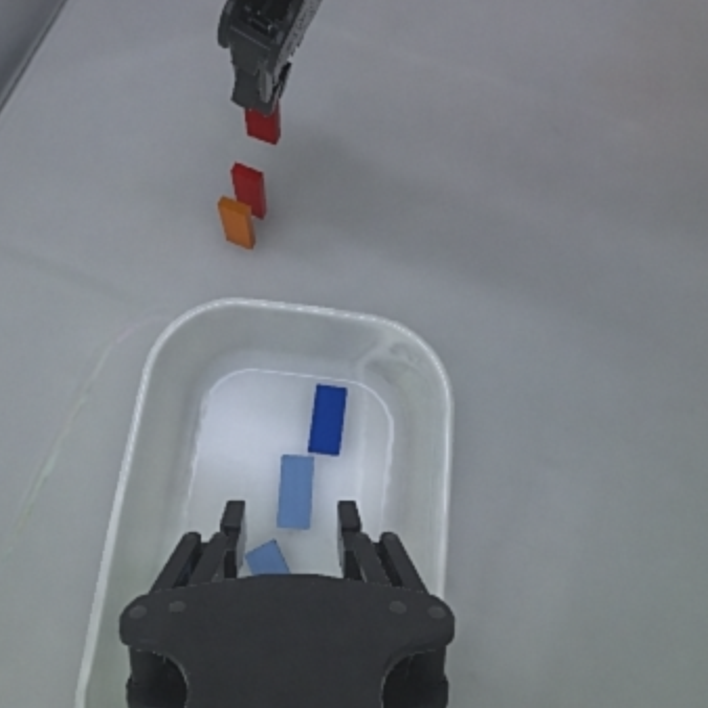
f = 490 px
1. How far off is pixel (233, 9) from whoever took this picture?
19.4 centimetres
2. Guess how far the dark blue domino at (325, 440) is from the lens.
29.7 centimetres
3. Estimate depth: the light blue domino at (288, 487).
28.6 centimetres
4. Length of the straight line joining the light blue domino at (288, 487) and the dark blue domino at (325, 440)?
3.6 centimetres
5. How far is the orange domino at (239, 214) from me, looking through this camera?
30.2 centimetres
